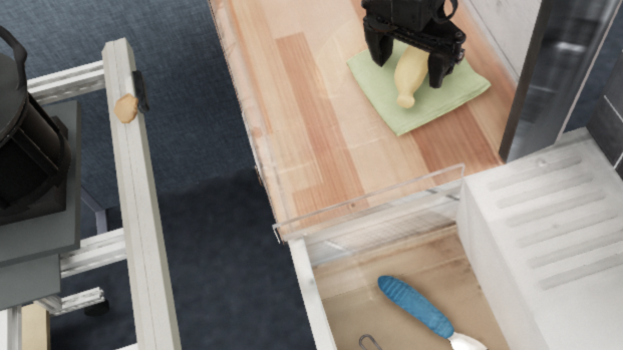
1. What's the depth of the fork at (398, 292) in this frame, in centimeters? Roughly is fine.
53 cm
2. In terms of distance from the camera, does the spot at pixel (20, 225) exceed the spot at pixel (491, 31)? Write 1 for yes and 0 for no.
0
3. Depth-wise, which is further back, the spot at pixel (417, 148) or the spot at pixel (192, 214)?
the spot at pixel (192, 214)
4. Identify whichever of the spot at pixel (351, 0) and the spot at pixel (97, 315) lies farther from the camera.
the spot at pixel (97, 315)
5. What's the distance to the spot at pixel (286, 298) from the camera position, in centimeters? Roughly is fine.
103 cm
